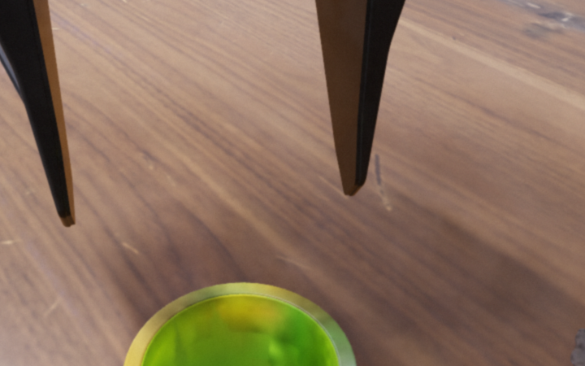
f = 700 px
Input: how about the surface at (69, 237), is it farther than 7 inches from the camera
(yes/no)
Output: yes
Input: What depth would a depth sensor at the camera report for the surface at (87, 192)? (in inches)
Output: approximately 11.1 inches
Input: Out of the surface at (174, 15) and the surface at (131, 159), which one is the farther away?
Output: the surface at (174, 15)
